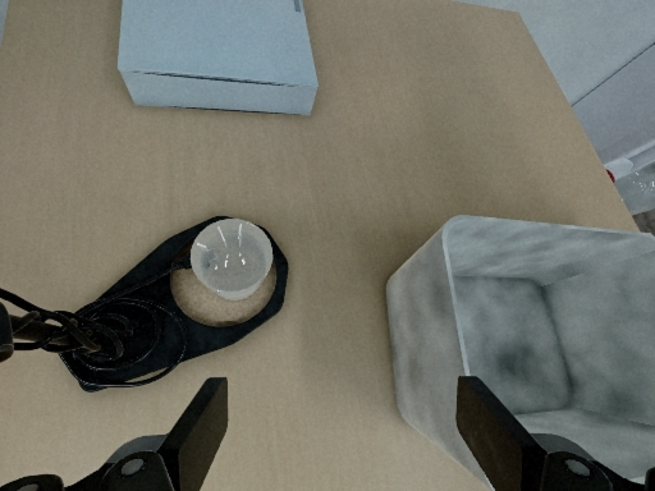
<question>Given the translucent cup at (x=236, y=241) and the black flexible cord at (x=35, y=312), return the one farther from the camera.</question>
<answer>the translucent cup</answer>
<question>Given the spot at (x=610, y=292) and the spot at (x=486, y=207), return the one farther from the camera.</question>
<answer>the spot at (x=486, y=207)</answer>
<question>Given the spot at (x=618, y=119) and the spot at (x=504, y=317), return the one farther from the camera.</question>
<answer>the spot at (x=618, y=119)</answer>
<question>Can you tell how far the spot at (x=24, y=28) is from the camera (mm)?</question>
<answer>389 millimetres</answer>
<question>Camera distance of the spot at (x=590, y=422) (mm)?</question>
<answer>346 millimetres</answer>
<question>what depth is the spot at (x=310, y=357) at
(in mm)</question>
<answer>339 millimetres</answer>
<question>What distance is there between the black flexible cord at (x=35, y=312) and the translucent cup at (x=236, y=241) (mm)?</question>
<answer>177 millimetres</answer>
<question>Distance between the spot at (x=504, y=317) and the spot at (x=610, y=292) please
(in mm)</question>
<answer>127 millimetres</answer>
